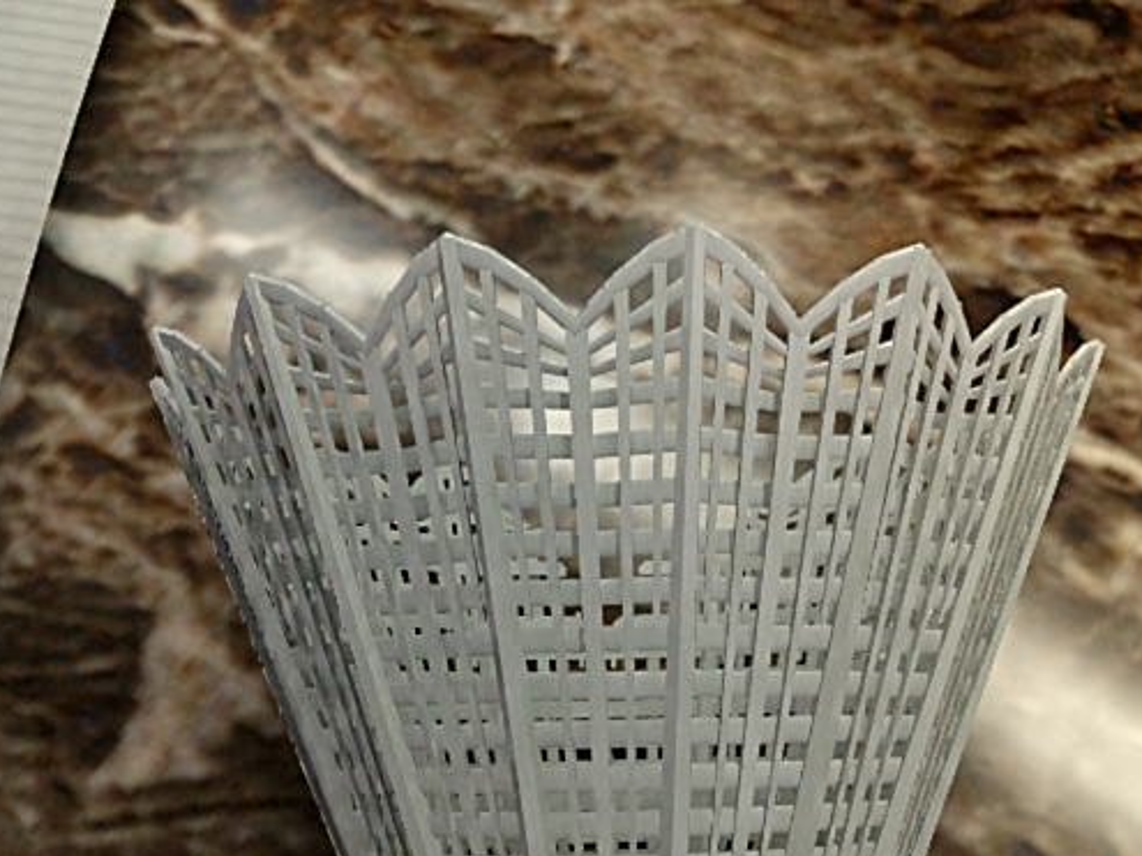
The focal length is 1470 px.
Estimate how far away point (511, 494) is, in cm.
7.5
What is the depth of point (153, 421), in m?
0.132
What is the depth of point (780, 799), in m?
0.112
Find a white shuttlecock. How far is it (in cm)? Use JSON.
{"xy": [310, 603], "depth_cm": 8.4}
